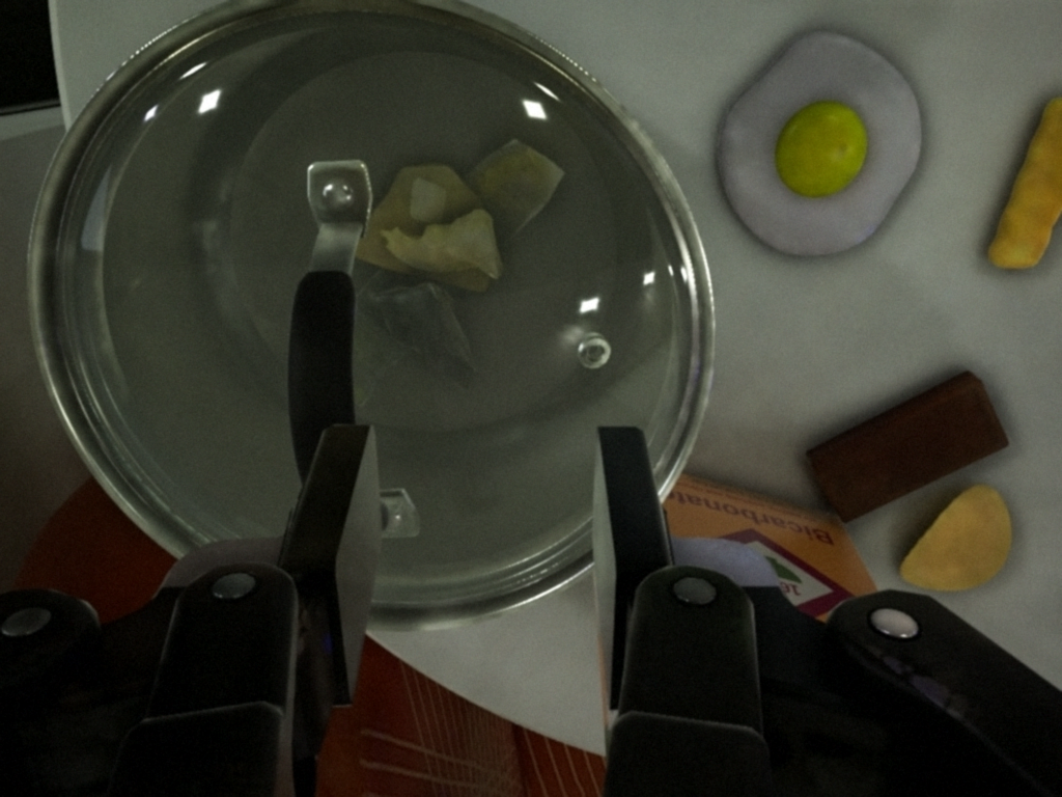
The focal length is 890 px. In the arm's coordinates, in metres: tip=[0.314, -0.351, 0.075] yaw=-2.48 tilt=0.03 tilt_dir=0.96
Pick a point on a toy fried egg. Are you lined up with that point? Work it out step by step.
Toy fried egg: pixel (853, 118)
Spot straight below the gripper: (511, 312)
Error right in the image ≈ 0.107 m
Error up in the image ≈ 0.033 m
Image right, in the arm's axes = (cos(yaw), sin(yaw)) = (cos(-2.48), sin(-2.48)) = (-0.789, -0.614)
Image up, in the arm's axes = (-sin(yaw), cos(yaw)) = (0.614, -0.789)
Move = error right · image right + error up · image up = 0.107 · (-0.789, -0.614) + 0.033 · (0.614, -0.789) = (-0.064, -0.092) m
Target = tip + move = (0.314, -0.351) + (-0.064, -0.092) = (0.250, -0.443) m
Length of the move = √((-0.064)² + (-0.092)²) = 0.112 m
Lined up (within 0.02 m)? 0.112 ≥ 0.02, so no
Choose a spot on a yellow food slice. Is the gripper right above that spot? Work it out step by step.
Yellow food slice: pixel (953, 537)
Spot straight below the gripper: (511, 312)
Error right in the image ≈ 0.171 m
Error up in the image ≈ -0.126 m
Image right, in the arm's axes = (cos(yaw), sin(yaw)) = (cos(-2.48), sin(-2.48)) = (-0.789, -0.614)
Image up, in the arm's axes = (-sin(yaw), cos(yaw)) = (0.614, -0.789)
Move = error right · image right + error up · image up = 0.171 · (-0.789, -0.614) + (-0.126) · (0.614, -0.789) = (-0.212, -0.006) m
Target = tip + move = (0.314, -0.351) + (-0.212, -0.006) = (0.102, -0.357) m
Length of the move = √((-0.212)² + (-0.006)²) = 0.212 m
Lined up (within 0.02 m)? 0.212 ≥ 0.02, so no
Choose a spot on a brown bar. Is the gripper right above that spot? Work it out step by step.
Brown bar: pixel (905, 445)
Spot straight below the gripper: (511, 312)
Error right in the image ≈ 0.144 m
Error up in the image ≈ -0.085 m
Image right, in the arm's axes = (cos(yaw), sin(yaw)) = (cos(-2.48), sin(-2.48)) = (-0.789, -0.614)
Image up, in the arm's axes = (-sin(yaw), cos(yaw)) = (0.614, -0.789)
Move = error right · image right + error up · image up = 0.144 · (-0.789, -0.614) + (-0.085) · (0.614, -0.789) = (-0.166, -0.021) m
Target = tip + move = (0.314, -0.351) + (-0.166, -0.021) = (0.148, -0.372) m
Length of the move = √((-0.166)² + (-0.021)²) = 0.167 m
Lined up (within 0.02 m)? 0.167 ≥ 0.02, so no
